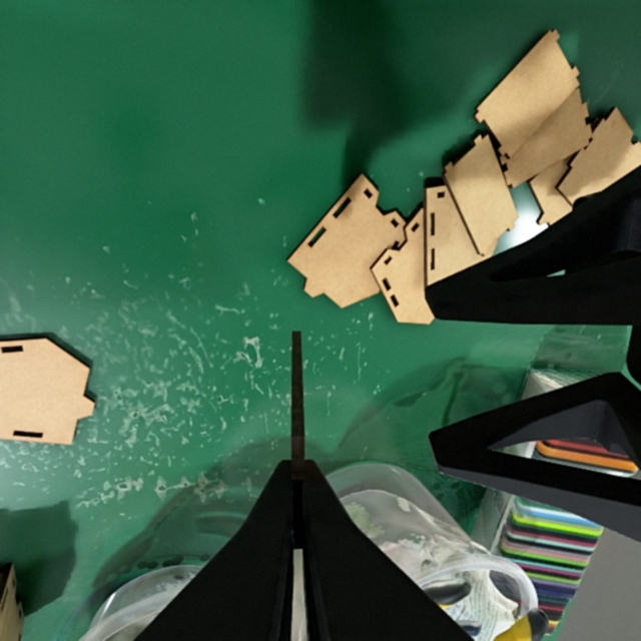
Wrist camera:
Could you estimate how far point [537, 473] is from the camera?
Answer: 4.7 inches
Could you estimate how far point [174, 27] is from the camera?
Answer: 6.9 inches
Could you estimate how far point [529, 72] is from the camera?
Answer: 9.0 inches
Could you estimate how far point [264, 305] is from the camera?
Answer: 9.0 inches
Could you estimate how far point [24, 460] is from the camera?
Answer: 8.4 inches
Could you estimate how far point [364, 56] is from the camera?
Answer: 8.0 inches
